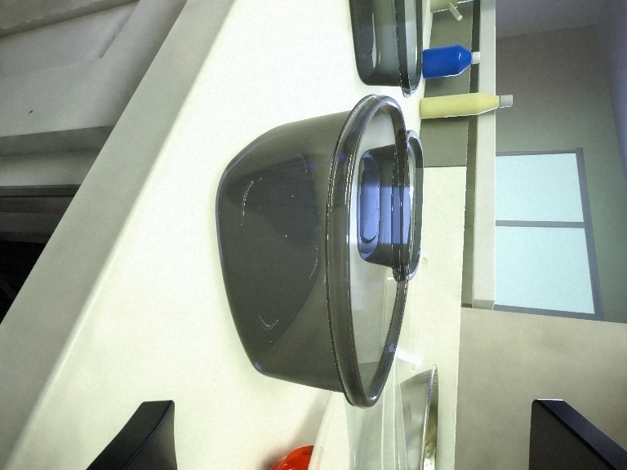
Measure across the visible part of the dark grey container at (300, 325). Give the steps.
Actual size ≈ 13.6 cm
Edges: (313, 117), (313, 387)
Size in the image = 387 - 117 = 270 px
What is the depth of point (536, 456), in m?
0.088
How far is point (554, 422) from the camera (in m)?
0.082
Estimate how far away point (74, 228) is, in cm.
14.5
